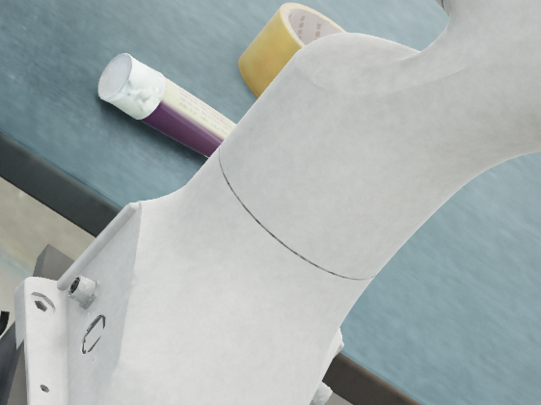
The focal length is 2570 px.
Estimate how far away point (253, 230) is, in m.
1.348
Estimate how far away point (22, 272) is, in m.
3.069
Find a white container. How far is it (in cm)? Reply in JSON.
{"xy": [197, 135], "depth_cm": 170.6}
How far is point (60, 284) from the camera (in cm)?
144.4
